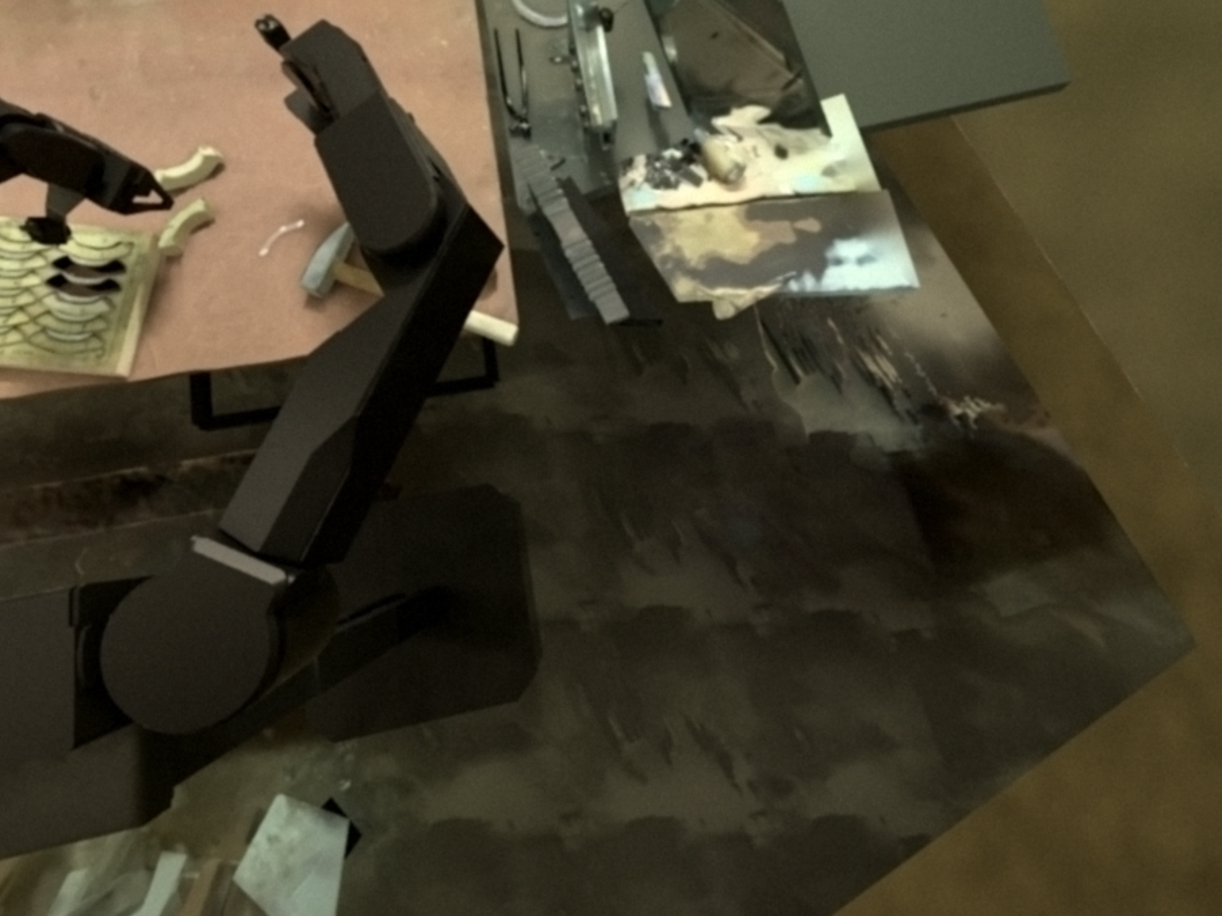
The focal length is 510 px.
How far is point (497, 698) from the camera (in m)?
1.386
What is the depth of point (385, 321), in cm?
41.0
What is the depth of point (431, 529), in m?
1.454
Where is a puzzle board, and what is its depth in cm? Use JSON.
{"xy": [11, 284], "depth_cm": 69.2}
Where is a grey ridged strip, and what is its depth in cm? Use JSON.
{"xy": [558, 214], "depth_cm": 74.5}
